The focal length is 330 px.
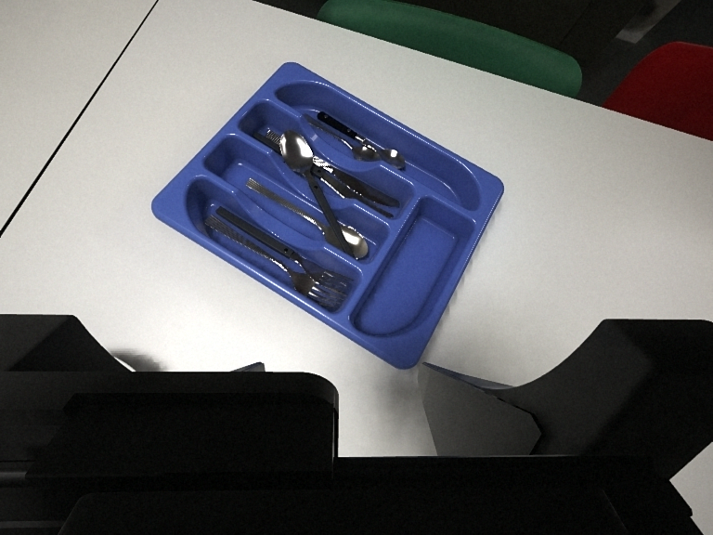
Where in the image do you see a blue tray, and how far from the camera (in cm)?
(430, 263), 43.9 cm

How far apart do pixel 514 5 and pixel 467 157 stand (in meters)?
1.239

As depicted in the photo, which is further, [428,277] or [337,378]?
[428,277]

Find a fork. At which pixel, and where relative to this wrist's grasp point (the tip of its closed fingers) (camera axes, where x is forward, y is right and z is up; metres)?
[305, 281], offset (0.249, -0.056, 0.031)

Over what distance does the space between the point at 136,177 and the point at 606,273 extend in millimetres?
651

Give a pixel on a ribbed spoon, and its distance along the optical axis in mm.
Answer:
(267, 192), 437 mm

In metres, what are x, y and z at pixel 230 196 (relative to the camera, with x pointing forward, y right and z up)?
(0.393, -0.149, 0.084)

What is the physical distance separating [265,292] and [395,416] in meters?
0.211

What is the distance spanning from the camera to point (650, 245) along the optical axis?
492 millimetres

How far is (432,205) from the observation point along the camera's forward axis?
0.430 m

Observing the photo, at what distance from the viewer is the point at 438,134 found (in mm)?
508

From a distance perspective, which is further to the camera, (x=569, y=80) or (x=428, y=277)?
(x=569, y=80)

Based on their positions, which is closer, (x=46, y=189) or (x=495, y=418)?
(x=495, y=418)

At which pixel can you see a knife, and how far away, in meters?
[389, 201], 0.455 meters

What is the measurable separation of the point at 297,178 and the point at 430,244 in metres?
0.199

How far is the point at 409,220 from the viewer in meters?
0.419

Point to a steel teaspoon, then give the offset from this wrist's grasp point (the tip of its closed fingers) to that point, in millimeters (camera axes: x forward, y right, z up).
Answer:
[357,151], offset (316, 9, 215)

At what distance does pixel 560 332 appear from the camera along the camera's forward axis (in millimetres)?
433

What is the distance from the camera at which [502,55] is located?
1.908 ft

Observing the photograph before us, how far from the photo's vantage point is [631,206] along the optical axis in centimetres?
51.0

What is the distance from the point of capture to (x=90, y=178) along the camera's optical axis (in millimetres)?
421

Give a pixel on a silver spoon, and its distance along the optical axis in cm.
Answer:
(296, 161), 44.6 cm

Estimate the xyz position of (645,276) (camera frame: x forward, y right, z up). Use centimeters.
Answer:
(47.5, 41.4, -1.3)
